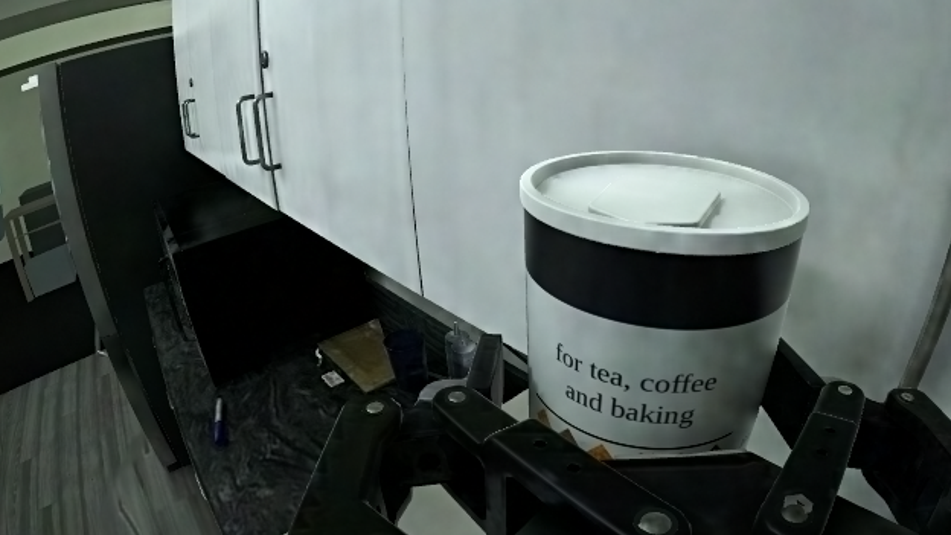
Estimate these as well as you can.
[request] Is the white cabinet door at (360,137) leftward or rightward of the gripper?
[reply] left
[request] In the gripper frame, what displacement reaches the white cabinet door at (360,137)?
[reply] left: 8.0 inches / up: 2.8 inches / forward: 11.3 inches
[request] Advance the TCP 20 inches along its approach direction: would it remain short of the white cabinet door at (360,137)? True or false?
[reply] false
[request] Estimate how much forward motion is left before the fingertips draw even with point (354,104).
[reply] 11.3 inches
